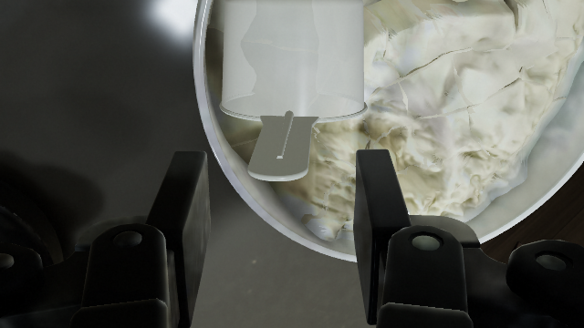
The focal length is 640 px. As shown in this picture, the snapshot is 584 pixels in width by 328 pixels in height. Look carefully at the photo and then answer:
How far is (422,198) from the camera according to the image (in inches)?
9.93

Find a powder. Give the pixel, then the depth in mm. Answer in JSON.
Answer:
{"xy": [385, 106], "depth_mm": 253}

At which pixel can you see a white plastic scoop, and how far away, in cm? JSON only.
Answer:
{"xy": [297, 77], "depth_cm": 19.0}

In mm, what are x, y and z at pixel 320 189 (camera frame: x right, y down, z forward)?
(11, 10, 244)

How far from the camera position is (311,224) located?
24.5 centimetres

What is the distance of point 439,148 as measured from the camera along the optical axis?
0.846ft

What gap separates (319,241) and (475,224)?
68 mm

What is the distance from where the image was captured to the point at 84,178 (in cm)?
28.2

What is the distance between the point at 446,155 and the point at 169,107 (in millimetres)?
119

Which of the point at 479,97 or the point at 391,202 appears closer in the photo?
the point at 391,202

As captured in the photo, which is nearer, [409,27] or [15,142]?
[409,27]

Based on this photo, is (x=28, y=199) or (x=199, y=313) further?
(x=199, y=313)

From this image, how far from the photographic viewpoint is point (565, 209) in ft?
5.088

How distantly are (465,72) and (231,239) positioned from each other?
0.446 ft

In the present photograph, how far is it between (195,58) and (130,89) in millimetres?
79

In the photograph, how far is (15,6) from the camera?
250mm

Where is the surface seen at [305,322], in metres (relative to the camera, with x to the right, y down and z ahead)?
(0.007, 0.084, 0.340)

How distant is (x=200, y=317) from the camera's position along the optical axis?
324 millimetres

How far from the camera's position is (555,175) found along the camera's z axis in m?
0.257
